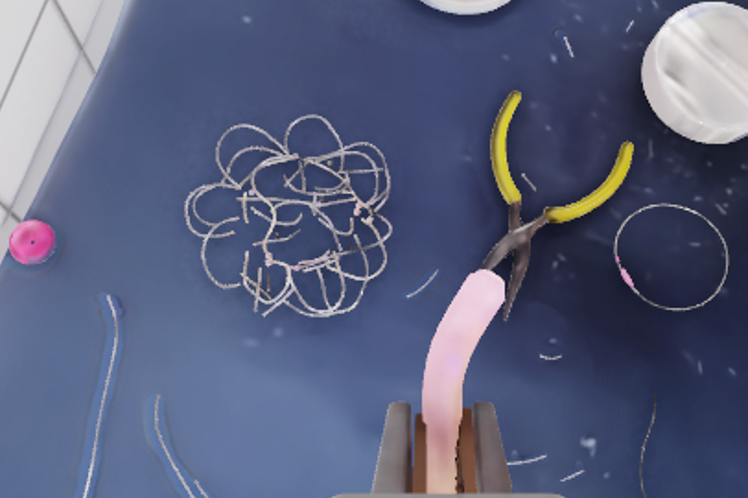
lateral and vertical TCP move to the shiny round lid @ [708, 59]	right by 15.1 centimeters / up by 0.7 centimeters
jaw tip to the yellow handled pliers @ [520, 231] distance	36.2 centimeters
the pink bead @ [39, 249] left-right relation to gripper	left
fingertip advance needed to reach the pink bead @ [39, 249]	31.8 centimeters
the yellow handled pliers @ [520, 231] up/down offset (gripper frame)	down by 7.8 centimeters
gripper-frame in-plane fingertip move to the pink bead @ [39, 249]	left by 20.3 centimeters / down by 7.7 centimeters
